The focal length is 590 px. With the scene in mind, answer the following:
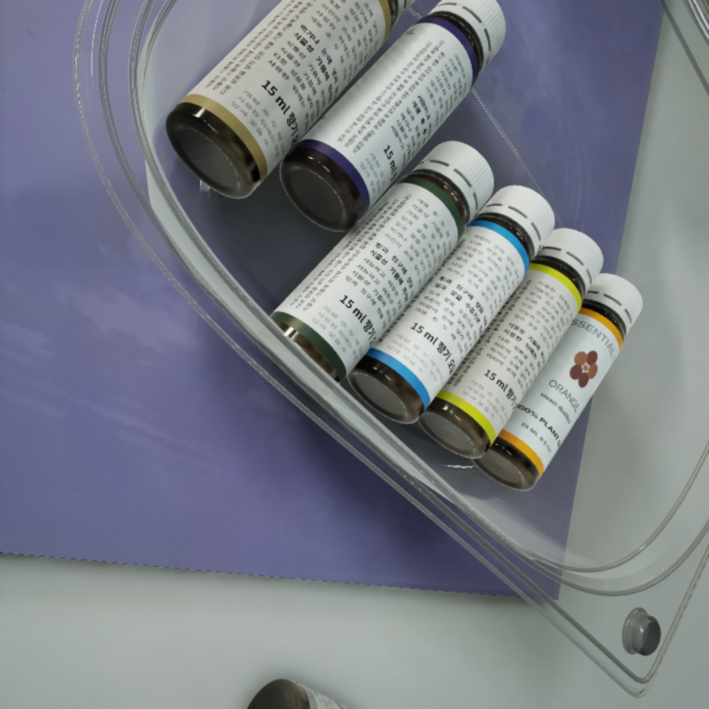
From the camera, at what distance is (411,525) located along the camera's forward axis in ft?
0.584

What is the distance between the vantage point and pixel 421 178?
6.01 inches

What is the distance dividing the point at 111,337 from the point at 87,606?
62 mm

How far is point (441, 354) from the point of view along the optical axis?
150mm

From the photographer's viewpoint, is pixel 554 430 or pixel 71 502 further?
pixel 554 430

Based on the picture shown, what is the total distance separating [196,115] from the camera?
12.0cm

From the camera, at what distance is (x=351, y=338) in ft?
0.447

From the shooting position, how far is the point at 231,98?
122mm

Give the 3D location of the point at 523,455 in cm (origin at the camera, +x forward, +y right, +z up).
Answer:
(16.7, 4.8, -2.9)

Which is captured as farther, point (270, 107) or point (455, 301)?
point (455, 301)

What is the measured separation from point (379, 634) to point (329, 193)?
0.423ft

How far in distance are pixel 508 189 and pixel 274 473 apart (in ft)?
0.351

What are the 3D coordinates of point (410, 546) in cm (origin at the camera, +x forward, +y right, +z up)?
(17.8, 1.7, -5.8)

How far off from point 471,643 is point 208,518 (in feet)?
0.350

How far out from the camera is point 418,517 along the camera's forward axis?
18.0 cm

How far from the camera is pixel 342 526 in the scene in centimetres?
16.5

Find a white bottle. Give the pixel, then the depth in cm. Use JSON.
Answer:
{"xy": [298, 55], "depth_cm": 12.9}

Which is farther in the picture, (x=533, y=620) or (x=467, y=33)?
(x=533, y=620)
